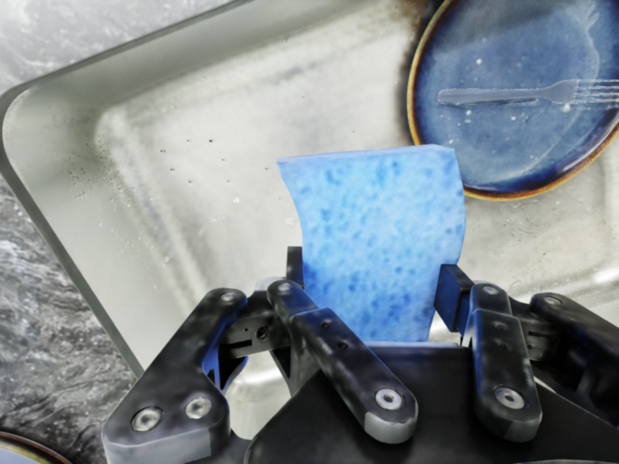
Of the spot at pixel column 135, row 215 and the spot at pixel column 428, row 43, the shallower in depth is the spot at pixel column 428, row 43.
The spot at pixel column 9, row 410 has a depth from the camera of 31 centimeters.
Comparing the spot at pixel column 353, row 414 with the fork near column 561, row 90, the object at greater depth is the fork near column 561, row 90.
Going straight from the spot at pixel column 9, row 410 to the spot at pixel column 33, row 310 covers 11 centimeters.
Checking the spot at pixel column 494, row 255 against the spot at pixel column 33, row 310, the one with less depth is the spot at pixel column 33, row 310.
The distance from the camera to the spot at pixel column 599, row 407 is 10 centimeters.
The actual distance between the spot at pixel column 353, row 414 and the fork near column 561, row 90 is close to 40 centimeters.
